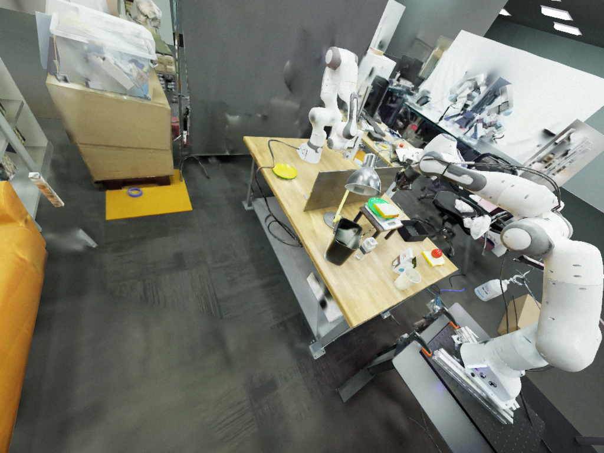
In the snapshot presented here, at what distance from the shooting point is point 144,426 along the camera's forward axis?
3.436 ft

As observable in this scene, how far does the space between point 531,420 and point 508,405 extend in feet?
0.556

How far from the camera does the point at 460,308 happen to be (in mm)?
1160

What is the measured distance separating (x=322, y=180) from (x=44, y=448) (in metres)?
1.720

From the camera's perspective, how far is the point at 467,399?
84.3 cm

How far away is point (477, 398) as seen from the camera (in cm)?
84.7

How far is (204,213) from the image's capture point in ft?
6.577

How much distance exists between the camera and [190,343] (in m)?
1.319

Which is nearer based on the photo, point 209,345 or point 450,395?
point 450,395

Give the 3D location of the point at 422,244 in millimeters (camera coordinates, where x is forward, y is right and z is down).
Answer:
(1443, 798, 120)

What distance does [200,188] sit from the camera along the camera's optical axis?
219.4cm

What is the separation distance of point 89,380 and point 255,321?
86.0 centimetres

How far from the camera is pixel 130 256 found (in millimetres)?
1553

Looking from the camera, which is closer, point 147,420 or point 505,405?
point 505,405

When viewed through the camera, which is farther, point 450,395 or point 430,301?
point 430,301

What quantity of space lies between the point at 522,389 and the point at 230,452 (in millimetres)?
1387

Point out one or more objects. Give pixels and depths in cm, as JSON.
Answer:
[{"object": "desk lamp", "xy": [360, 178], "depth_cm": 87.9}, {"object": "white cup", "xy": [411, 279], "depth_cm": 112.5}, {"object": "black open box", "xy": [419, 231], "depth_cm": 149.6}, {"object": "clear rectangular container", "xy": [364, 252], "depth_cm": 111.9}, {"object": "bread slice", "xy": [384, 209], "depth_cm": 122.0}, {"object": "black trash bin", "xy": [341, 236], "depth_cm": 120.2}]

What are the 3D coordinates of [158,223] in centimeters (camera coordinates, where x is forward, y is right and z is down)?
(179.3, -118.6, -2.2)
